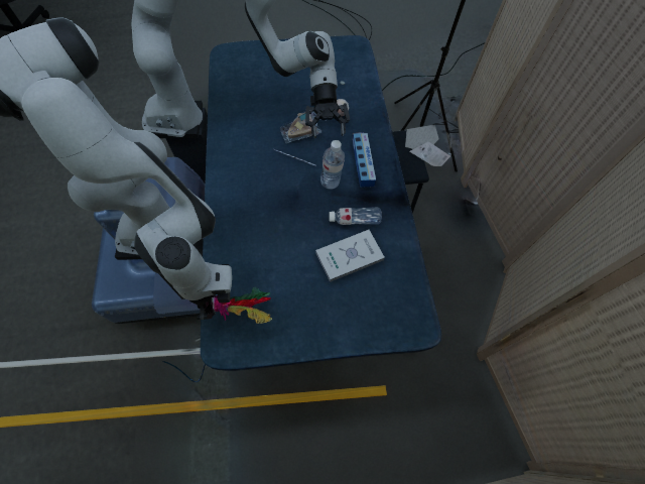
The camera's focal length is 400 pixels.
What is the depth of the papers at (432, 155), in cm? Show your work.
True size ≈ 14.2 cm
Edges: (418, 146), (444, 163)
Size in pixels = √((444 − 418)² + (163 − 146)²) = 31 px
Depth = focal length × true size / size in pixels = 400 × 14.2 / 31 = 183.2 cm
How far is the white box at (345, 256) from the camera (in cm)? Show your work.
True size ≈ 19.4 cm
Edges: (322, 266), (377, 244)
Size in pixels = √((377 − 322)² + (266 − 244)²) = 59 px
Depth = focal length × true size / size in pixels = 400 × 19.4 / 59 = 131.5 cm
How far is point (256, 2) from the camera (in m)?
1.106
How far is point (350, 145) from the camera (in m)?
1.501
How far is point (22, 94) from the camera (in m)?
0.662
